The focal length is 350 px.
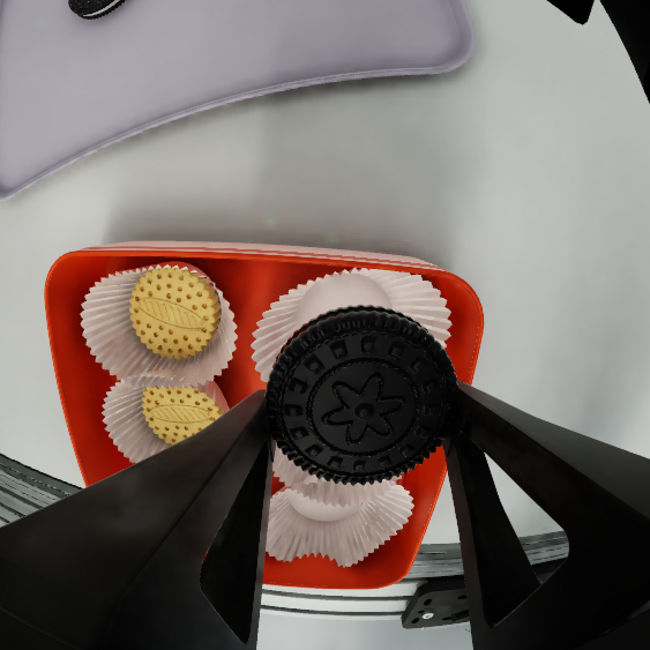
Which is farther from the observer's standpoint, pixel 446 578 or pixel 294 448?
pixel 446 578

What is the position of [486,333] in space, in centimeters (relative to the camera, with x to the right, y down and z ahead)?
(9.0, 0.4, 18.4)

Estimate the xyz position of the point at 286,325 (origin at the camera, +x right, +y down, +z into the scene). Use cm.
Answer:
(-1.8, 0.0, 17.0)

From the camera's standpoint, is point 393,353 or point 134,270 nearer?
point 393,353

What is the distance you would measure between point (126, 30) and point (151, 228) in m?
0.127

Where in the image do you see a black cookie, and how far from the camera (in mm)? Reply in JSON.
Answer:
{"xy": [380, 372], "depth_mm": 82}

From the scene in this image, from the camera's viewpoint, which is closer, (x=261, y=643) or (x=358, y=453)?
(x=358, y=453)

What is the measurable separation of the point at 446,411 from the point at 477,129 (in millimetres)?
151

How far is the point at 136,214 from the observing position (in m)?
0.166

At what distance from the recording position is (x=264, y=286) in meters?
0.175

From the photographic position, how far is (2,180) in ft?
0.500

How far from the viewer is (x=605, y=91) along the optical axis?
0.462 feet

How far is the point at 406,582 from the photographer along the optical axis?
0.758 ft

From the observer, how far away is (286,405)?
0.084 m

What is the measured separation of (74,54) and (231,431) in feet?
0.793

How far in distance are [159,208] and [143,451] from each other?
136 mm

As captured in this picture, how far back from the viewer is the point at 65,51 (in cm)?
13.1

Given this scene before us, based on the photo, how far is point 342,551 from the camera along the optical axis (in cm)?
19.7
